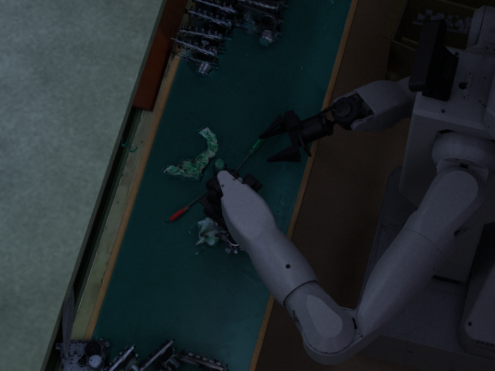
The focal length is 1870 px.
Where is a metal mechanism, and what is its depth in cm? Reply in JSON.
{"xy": [249, 19], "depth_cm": 467.2}
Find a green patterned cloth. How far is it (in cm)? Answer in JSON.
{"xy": [207, 156], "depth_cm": 453.8}
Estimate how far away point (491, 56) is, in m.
4.140
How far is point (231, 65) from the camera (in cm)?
466.2
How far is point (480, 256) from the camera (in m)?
4.825
